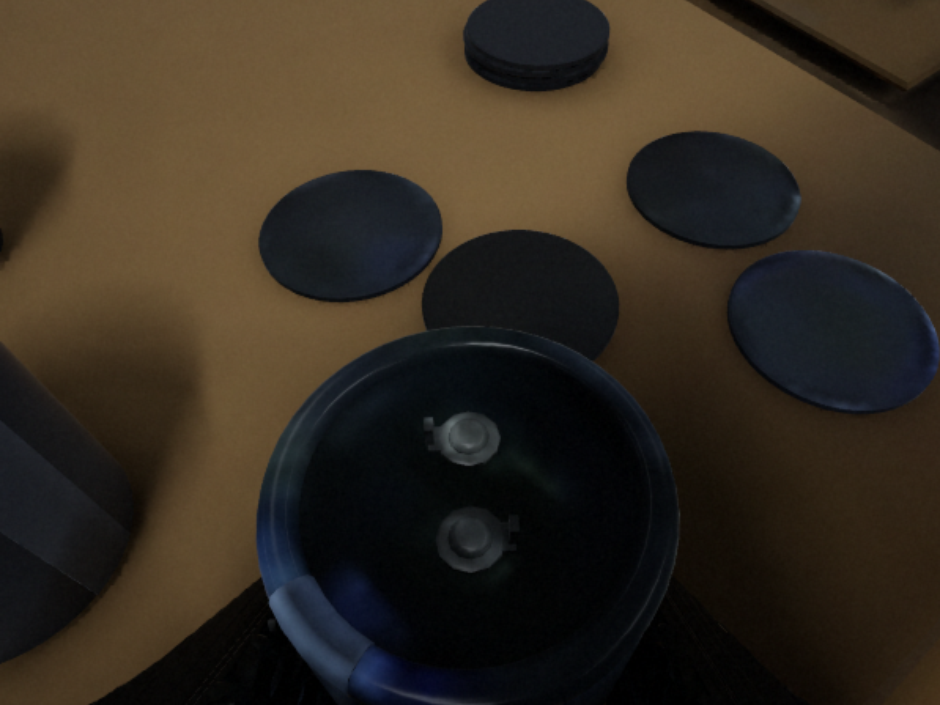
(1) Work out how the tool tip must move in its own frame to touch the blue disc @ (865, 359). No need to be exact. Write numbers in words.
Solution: Right: seven centimetres, up: one centimetre, forward: five centimetres.
